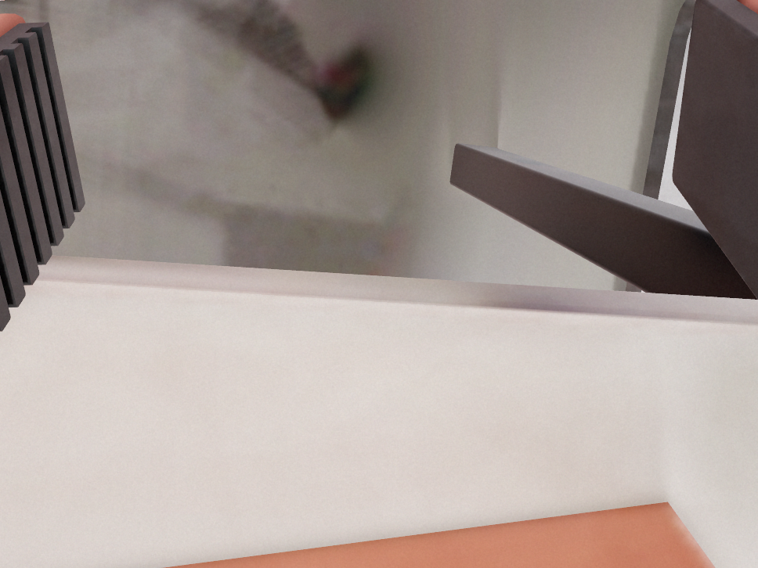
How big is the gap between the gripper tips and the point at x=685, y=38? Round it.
The distance from the fingertips to the point at x=685, y=38 is 43cm.
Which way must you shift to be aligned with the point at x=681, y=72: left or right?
Relative to the gripper, the point at x=681, y=72 is on the right.
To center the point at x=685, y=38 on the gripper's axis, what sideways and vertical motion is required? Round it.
The sideways and vertical offset from the gripper's axis to the point at x=685, y=38 is 16cm to the right and 9cm down.
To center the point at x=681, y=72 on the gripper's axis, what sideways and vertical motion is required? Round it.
The alignment correction needed for the point at x=681, y=72 in the gripper's own frame is 16cm to the right and 11cm down.
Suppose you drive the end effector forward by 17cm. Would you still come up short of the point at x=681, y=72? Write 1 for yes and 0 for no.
1
